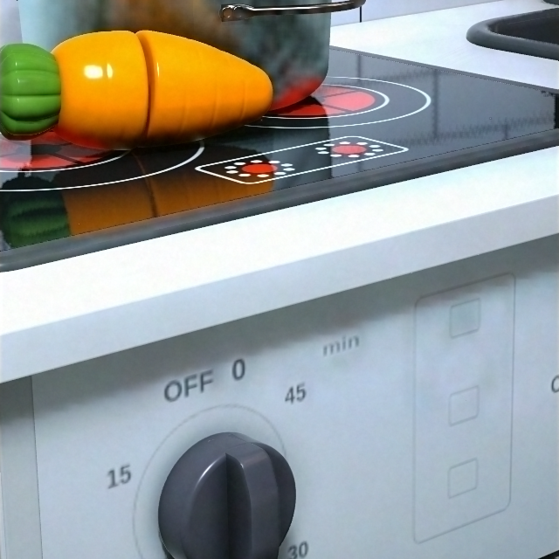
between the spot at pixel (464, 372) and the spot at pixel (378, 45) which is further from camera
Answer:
the spot at pixel (378, 45)
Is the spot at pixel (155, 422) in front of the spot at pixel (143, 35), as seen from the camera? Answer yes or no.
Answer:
yes
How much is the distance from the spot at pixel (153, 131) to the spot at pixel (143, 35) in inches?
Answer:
~1.2 inches
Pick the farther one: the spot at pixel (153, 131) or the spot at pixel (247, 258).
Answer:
the spot at pixel (153, 131)
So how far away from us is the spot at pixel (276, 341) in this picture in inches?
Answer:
~19.9 inches
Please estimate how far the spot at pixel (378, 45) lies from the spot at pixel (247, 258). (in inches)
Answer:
~12.6 inches
